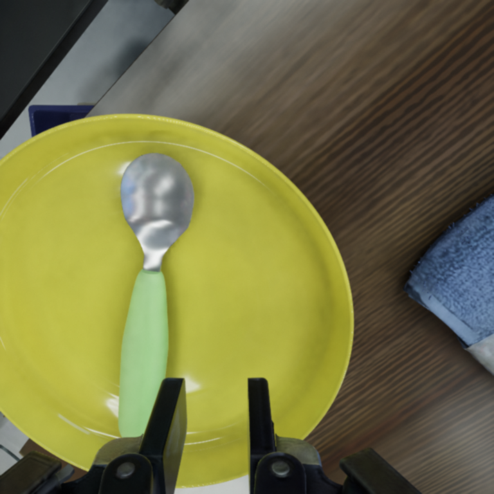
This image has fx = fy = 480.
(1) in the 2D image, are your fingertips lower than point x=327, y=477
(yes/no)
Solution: No
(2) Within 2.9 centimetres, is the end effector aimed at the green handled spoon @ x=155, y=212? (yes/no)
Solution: No
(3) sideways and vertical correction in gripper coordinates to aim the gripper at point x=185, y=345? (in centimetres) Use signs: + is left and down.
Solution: 2.0, 1.9
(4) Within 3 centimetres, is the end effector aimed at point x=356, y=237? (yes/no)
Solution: No
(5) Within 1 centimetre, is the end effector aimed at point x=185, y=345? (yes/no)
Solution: No
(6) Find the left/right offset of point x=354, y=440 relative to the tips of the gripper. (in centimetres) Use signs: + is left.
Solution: -8.5
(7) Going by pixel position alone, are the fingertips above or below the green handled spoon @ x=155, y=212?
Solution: Below
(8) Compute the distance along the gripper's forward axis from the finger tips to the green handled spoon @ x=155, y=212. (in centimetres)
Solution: 7.0
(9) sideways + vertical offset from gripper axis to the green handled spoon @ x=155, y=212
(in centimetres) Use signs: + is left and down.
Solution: 3.0, -4.8
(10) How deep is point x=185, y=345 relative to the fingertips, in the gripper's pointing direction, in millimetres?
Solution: 70
